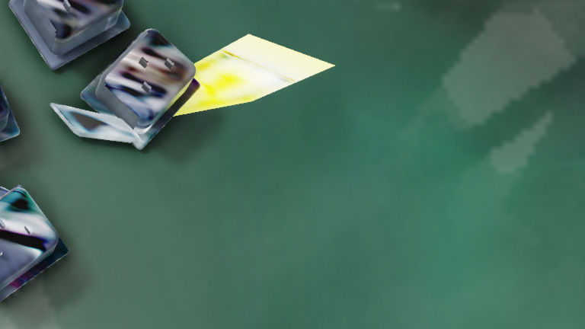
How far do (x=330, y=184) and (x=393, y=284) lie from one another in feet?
0.19

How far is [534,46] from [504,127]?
0.164ft

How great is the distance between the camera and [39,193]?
0.65 metres

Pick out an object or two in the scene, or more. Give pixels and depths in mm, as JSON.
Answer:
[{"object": "small glossy block", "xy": [147, 65], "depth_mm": 640}]

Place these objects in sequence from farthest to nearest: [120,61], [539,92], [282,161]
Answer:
1. [539,92]
2. [282,161]
3. [120,61]

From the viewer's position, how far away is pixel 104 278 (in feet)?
2.13

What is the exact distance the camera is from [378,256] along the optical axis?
2.244 ft

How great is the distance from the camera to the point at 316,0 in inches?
27.82

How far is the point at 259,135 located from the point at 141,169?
0.06 metres

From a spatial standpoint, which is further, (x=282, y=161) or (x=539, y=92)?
(x=539, y=92)

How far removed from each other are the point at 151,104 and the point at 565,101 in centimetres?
23.0

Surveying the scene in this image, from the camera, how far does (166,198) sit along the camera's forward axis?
0.66 metres

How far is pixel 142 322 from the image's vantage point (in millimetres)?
648

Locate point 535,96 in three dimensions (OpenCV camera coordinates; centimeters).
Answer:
(12.9, -3.6, 72.5)

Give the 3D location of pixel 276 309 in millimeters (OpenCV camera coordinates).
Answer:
(-8, 71, 665)

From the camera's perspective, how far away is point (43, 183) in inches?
25.63

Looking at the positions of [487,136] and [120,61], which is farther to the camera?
[487,136]

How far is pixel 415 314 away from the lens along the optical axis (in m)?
0.68
